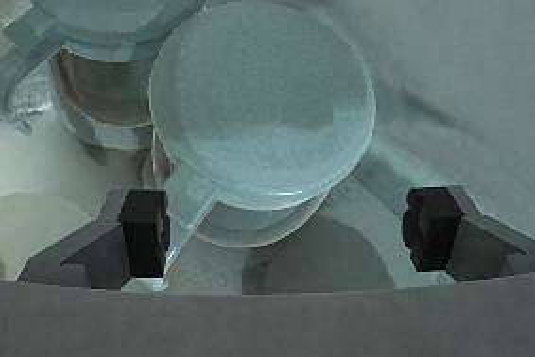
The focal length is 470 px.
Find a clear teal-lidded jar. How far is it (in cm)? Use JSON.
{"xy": [239, 129], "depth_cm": 16.2}
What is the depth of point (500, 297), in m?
0.068
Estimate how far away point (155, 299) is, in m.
0.073
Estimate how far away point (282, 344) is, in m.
0.063
